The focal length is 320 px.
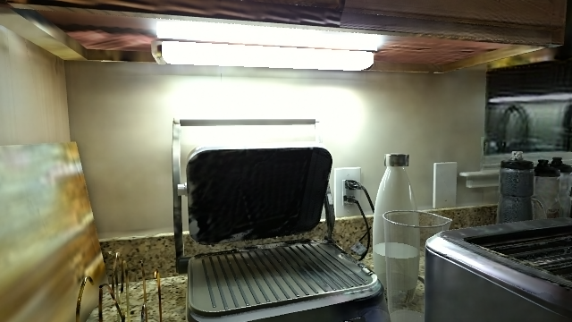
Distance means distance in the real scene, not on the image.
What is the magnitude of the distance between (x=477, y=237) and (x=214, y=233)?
1.552ft

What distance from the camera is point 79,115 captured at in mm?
670

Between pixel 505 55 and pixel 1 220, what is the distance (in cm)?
91.8

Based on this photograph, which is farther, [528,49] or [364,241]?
[364,241]

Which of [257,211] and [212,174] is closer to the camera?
[212,174]

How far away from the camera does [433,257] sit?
34.6 centimetres

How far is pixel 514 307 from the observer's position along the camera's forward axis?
26.0cm

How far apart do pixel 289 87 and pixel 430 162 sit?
17.72 inches

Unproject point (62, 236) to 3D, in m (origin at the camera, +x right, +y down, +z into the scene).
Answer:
(-0.361, 0.122, 0.518)

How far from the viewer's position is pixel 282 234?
2.336 ft

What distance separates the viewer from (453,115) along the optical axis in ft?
2.962

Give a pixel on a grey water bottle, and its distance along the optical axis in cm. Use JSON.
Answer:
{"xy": [522, 182], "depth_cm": 75.7}

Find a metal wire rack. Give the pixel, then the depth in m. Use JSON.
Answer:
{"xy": [113, 275], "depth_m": 0.419}

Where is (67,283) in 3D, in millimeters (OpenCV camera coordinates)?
(-345, 193, 508)

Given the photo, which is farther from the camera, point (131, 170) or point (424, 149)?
point (424, 149)

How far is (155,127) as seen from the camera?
70.9cm

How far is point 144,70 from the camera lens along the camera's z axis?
0.694 metres

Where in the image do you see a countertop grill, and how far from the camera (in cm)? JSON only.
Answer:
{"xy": [274, 200], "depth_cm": 65.8}

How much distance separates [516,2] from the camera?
20.90 inches

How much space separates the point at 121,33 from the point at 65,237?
14.08 inches
